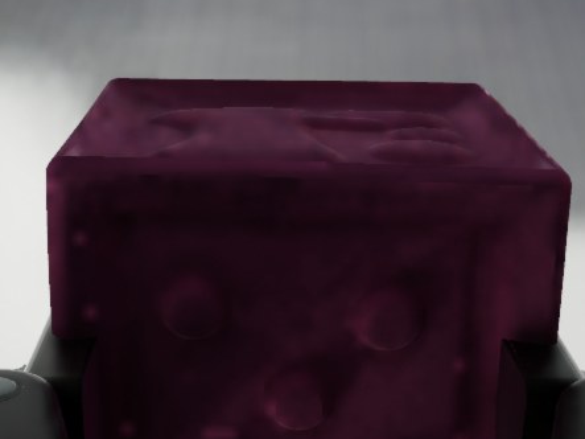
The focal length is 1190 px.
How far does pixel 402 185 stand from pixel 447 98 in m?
0.050

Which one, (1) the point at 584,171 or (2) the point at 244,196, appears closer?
(2) the point at 244,196

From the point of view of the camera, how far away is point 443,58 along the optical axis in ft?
0.847

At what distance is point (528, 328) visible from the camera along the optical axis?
0.127 metres

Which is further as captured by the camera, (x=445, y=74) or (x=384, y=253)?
(x=445, y=74)

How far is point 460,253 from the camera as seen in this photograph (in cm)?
12.7

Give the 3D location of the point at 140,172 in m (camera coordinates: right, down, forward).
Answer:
(-0.015, -0.005, 0.121)

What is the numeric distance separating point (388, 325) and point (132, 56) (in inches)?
5.66

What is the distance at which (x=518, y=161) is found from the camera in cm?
13.2

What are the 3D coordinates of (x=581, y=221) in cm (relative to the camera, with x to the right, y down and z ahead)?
(6.5, 0.0, 27.1)

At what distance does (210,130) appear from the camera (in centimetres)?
14.6

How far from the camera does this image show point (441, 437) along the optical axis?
0.133 m

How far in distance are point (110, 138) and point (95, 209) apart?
19 millimetres

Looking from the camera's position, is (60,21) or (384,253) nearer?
(384,253)

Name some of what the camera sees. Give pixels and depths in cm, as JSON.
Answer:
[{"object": "pink block", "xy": [288, 388], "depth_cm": 12.9}]

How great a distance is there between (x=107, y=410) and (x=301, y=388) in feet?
0.072

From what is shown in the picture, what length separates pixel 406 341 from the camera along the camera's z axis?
127 millimetres

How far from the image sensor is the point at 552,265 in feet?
0.408
